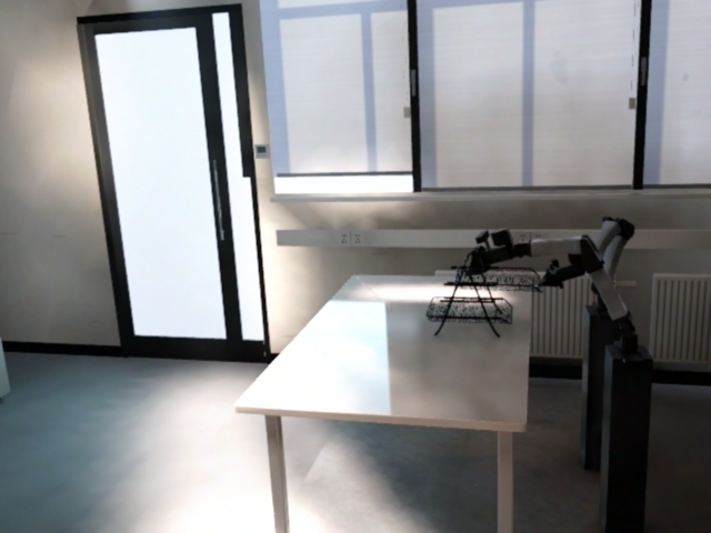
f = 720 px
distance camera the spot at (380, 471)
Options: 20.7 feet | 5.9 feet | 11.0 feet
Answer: 11.0 feet
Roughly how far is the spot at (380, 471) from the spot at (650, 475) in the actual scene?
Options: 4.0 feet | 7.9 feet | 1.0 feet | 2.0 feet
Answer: 4.0 feet
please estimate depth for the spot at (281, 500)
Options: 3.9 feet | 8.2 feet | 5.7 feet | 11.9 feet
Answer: 8.2 feet
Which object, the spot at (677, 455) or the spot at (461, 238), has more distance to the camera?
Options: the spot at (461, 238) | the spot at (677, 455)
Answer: the spot at (461, 238)
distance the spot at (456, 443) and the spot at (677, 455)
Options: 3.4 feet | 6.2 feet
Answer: 3.4 feet
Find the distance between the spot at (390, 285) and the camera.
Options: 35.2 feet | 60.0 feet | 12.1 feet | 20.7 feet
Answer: 12.1 feet
